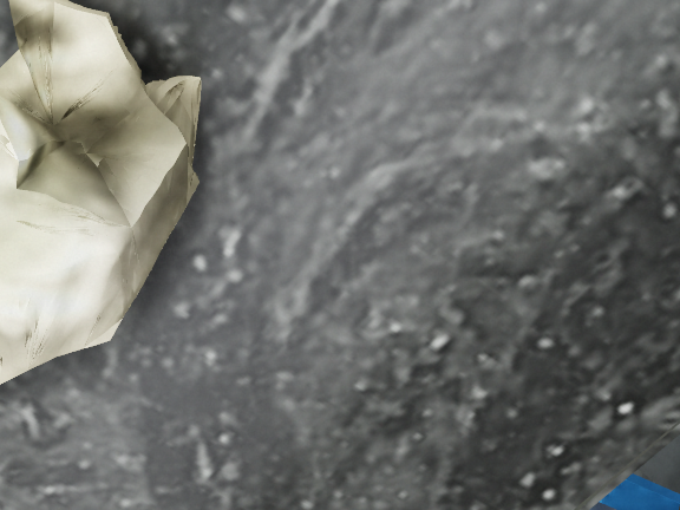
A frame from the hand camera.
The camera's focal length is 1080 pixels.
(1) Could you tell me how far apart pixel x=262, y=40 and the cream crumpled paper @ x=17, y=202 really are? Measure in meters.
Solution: 0.053 m
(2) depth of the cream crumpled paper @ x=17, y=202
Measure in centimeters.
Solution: 16.0 cm
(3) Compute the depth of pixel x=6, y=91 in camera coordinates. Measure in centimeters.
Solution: 16.5 cm
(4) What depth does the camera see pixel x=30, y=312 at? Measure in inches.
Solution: 7.0 in
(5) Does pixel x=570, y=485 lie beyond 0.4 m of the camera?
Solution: no
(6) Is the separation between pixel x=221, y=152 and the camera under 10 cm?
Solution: no
